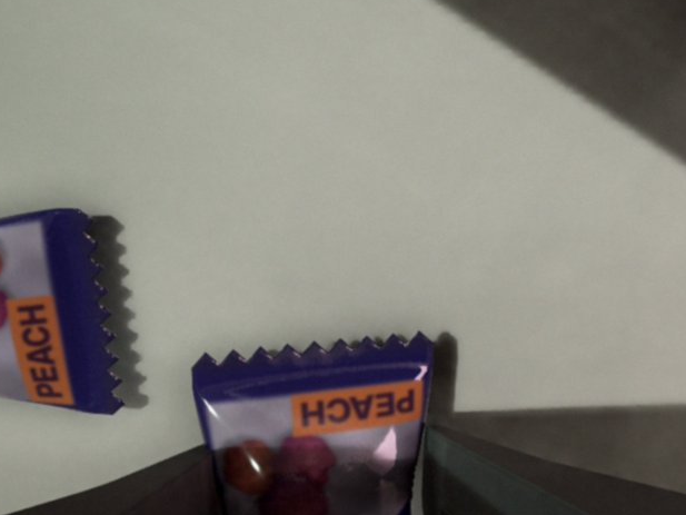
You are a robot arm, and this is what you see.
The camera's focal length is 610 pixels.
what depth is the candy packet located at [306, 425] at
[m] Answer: 0.087
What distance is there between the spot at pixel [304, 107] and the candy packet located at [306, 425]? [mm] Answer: 51
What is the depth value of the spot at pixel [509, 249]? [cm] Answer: 10.7
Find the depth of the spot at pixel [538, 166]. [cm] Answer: 10.4
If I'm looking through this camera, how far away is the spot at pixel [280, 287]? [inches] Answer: 4.2
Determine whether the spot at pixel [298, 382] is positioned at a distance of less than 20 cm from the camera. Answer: yep
